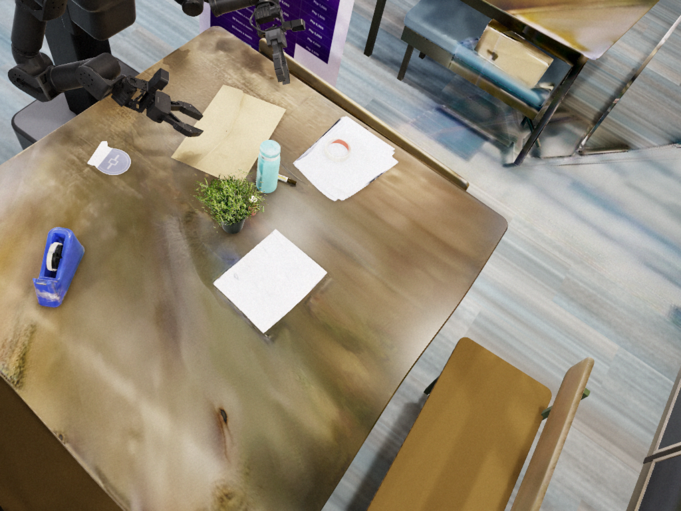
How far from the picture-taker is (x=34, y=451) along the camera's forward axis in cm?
173.2

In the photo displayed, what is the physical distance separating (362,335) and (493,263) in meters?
1.318

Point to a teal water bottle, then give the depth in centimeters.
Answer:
(266, 170), 185.0 centimeters

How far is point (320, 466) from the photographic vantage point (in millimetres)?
1560

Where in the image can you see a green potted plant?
(229, 205)

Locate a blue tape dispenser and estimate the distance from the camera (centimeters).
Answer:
(72, 253), 167.2 centimeters

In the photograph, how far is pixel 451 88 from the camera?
11.225ft

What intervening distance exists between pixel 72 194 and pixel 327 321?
0.893m

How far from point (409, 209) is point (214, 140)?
71.8 centimetres

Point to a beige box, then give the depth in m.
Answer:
(507, 44), 2.793 m

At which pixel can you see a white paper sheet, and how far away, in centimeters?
(275, 282), 180.4 centimeters

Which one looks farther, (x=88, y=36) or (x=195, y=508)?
(x=88, y=36)

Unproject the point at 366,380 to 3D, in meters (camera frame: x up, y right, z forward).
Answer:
(-0.361, 0.076, 1.699)

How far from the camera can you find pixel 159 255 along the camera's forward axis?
178.7 cm

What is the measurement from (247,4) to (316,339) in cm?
124.7

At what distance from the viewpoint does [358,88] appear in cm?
330.0

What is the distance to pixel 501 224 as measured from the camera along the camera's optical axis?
2.053m

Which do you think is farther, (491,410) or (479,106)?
(479,106)

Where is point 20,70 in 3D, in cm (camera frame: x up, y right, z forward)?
(55.8, -96.3, 176.6)

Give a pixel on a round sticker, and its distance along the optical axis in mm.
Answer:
(110, 156), 1928 mm

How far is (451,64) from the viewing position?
3043 mm

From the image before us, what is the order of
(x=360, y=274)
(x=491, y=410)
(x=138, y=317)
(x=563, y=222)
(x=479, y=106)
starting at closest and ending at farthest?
(x=138, y=317), (x=360, y=274), (x=491, y=410), (x=563, y=222), (x=479, y=106)

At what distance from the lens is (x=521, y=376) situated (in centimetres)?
210.7
